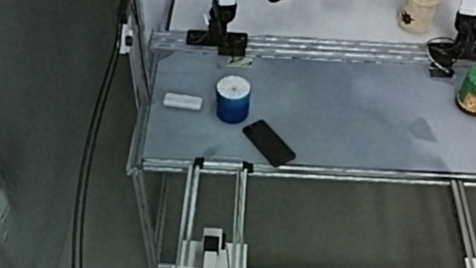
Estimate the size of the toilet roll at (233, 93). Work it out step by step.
True size ≈ 13.7 cm
Edge pixels: (233, 76), (233, 123)
Apparent size = 123 - 76 = 47 px
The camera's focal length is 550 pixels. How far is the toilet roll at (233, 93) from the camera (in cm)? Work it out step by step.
Depth = focal length · true size / apparent size = 550 · 13.7 / 47 = 160.3 cm
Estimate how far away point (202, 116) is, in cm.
166.7
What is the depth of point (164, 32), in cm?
187.3
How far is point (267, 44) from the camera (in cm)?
184.8
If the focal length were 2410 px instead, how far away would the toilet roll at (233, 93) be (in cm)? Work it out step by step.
Depth = focal length · true size / apparent size = 2410 · 13.7 / 47 = 702.5 cm
